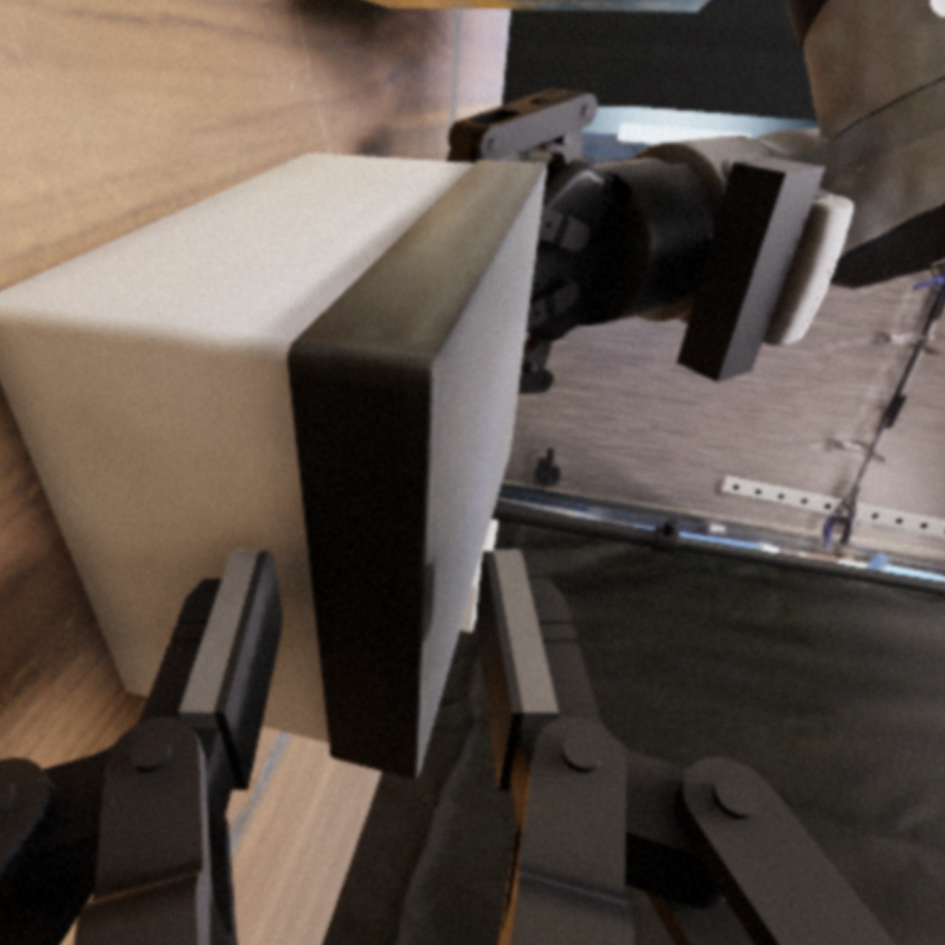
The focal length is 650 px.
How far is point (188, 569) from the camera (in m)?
0.142
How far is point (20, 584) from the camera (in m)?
0.138
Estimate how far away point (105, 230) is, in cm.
14.4
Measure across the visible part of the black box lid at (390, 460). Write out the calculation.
True size ~ 13.3 cm
Edges: (352, 763), (423, 212)
Size in pixels = sqrt((423 - 352)**2 + (763 - 212)**2) = 556 px
